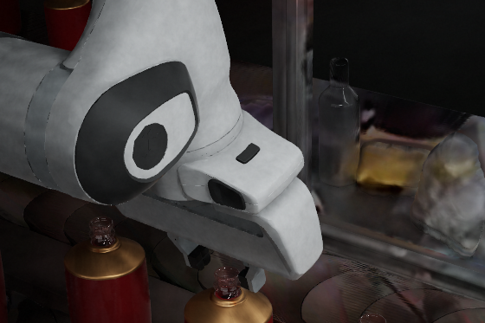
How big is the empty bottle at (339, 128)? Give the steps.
True size ≈ 19.2 cm
Edge pixels: (339, 57), (339, 186)
Size in the image = 186 - 57 = 129 px
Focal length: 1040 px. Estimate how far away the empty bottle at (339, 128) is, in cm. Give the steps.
Depth = focal length * true size / size in the image = 1040 * 19.2 / 129 = 154.8 cm
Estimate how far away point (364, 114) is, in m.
1.737
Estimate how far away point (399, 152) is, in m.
1.525
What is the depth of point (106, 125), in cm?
66.2
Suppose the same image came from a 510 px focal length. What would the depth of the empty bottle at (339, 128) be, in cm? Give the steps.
Depth = focal length * true size / size in the image = 510 * 19.2 / 129 = 75.9 cm
